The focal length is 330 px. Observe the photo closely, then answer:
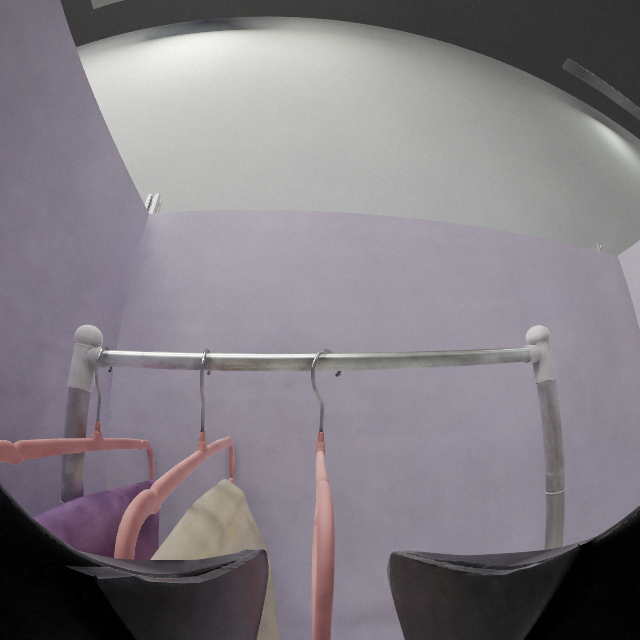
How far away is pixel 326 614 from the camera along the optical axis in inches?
3.06

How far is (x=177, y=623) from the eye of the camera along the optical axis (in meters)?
0.03

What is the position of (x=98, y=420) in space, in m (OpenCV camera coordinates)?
(-0.201, 0.091, 0.239)

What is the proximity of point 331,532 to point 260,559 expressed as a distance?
30 mm

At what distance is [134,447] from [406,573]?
360mm

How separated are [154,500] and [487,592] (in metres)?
0.14

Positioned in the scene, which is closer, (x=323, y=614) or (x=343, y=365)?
(x=323, y=614)

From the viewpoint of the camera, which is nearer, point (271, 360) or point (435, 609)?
point (435, 609)

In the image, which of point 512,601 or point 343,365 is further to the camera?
point 343,365

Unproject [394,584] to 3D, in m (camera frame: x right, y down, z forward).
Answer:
(0.022, 0.078, 0.073)

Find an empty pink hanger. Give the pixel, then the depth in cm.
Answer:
(319, 579), 8.4 cm

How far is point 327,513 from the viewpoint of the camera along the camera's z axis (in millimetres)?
101

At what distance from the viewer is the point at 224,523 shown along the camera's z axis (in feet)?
0.80

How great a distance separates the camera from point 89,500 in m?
0.20

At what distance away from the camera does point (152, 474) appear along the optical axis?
0.37 metres

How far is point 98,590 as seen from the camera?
0.050 ft

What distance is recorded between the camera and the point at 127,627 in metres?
0.02

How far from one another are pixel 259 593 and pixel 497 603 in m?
0.07
